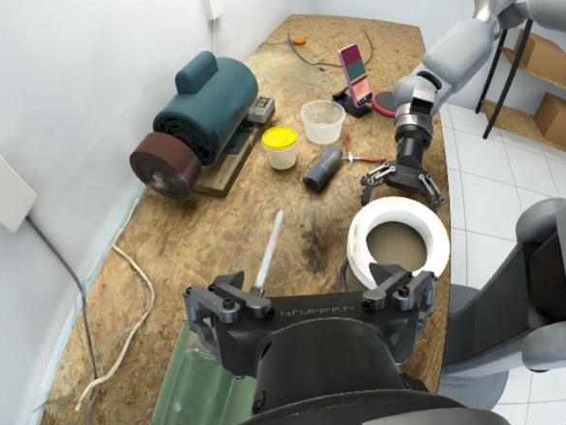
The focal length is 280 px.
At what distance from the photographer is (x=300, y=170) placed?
25.15 inches

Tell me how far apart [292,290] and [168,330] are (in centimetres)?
24.0

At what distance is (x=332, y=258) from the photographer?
511mm

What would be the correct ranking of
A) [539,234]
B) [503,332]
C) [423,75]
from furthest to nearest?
[423,75] → [503,332] → [539,234]

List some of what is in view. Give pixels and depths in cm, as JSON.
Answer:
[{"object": "brown sanding drum", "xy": [172, 174], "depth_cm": 50.1}, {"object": "white ring", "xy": [427, 228], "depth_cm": 28.9}, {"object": "blue motor", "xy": [204, 95], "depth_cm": 53.4}, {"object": "empty clear plastic tub", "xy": [314, 112], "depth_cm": 69.8}, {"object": "white cable", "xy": [79, 402], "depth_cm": 34.4}, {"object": "black phone stand", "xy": [347, 100], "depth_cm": 76.8}]

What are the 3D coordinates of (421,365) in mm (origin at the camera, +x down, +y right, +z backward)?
(252, 226, -380)

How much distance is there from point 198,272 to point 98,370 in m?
0.299

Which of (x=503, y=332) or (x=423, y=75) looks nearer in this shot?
(x=503, y=332)

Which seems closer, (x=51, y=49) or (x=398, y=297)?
(x=398, y=297)

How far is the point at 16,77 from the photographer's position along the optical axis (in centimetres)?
26.8

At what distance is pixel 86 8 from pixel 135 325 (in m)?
0.614

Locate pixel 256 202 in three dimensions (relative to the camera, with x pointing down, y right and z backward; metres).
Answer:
(-0.021, -0.057, -0.601)

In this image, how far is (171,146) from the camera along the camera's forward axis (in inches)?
18.68

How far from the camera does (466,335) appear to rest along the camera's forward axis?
591mm

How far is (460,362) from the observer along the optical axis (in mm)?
586

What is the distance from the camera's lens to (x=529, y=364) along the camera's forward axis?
0.263 m

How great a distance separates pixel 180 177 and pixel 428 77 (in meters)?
0.530

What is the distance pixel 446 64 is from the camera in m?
0.443
